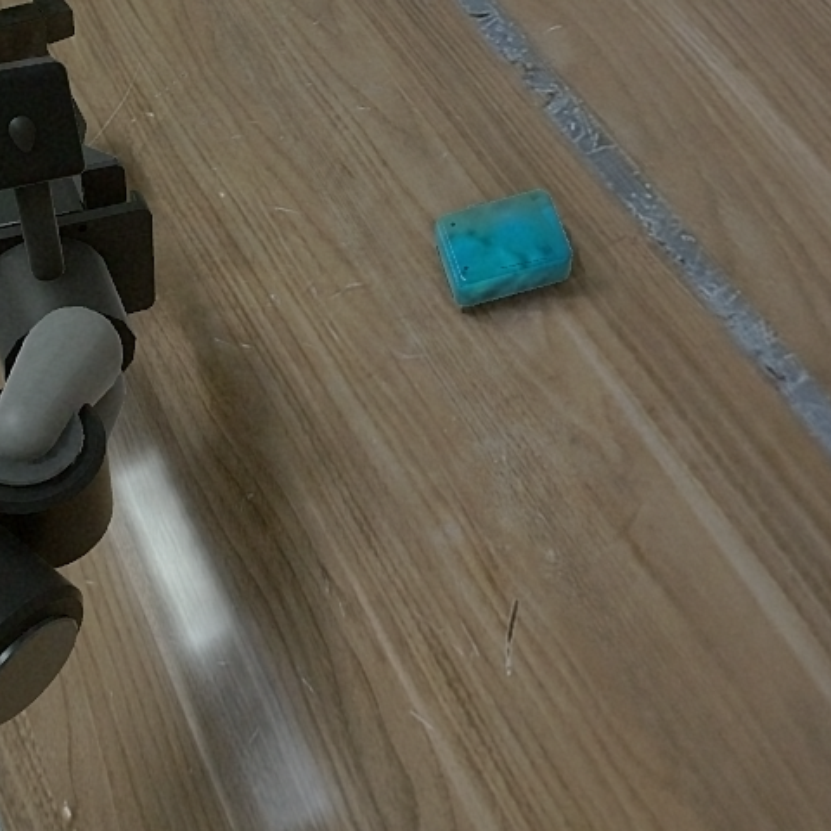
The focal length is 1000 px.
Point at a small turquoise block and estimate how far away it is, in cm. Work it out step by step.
Pixel: (508, 229)
Endpoints: (441, 263), (563, 230)
Size in pixels = √((563 − 441)² + (263 − 230)²) = 126 px
Real size ≈ 6.9 cm
Depth = focal length × real size ÷ size in pixels = 1000 × 6.9 ÷ 126 = 54.8 cm
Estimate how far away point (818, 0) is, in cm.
62.1
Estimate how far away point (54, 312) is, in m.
0.396
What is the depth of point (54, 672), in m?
0.356
